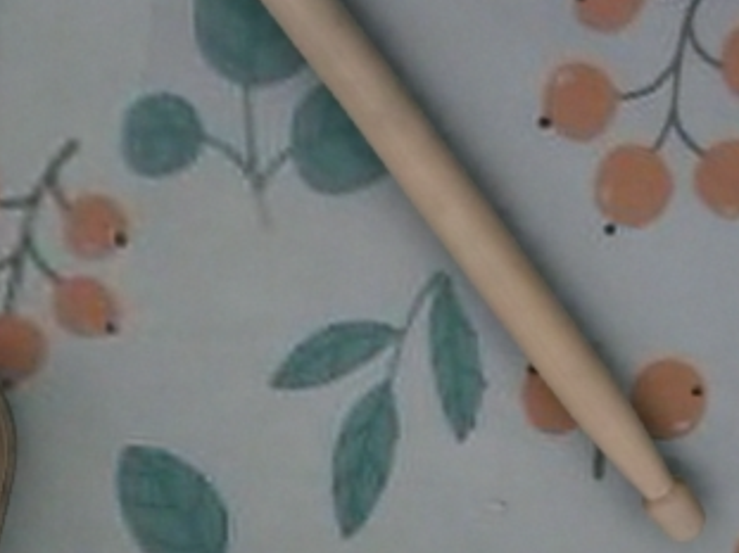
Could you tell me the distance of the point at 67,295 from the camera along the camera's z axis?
482 millimetres

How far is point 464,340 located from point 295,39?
10.0cm

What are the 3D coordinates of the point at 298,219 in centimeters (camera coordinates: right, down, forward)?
(-1.9, -1.5, 47.3)

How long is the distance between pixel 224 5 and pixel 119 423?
123 millimetres

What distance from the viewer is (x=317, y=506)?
0.51 metres

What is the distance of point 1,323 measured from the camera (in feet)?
1.59

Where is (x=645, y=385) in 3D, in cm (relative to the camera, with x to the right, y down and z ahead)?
(7.6, 3.0, 49.2)

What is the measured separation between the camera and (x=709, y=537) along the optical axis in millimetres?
511

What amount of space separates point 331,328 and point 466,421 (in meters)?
0.05

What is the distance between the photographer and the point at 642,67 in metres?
0.46

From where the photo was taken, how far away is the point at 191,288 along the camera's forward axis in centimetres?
48.1

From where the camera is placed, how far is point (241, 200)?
47.1 cm

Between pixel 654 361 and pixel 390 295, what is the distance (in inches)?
2.95

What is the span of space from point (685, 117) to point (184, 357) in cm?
14.9

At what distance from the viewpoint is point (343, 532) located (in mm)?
510

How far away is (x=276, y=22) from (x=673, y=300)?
0.13 meters

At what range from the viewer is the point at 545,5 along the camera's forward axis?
17.74 inches

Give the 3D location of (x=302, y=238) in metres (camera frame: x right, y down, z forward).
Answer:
(-0.018, -0.010, 0.475)
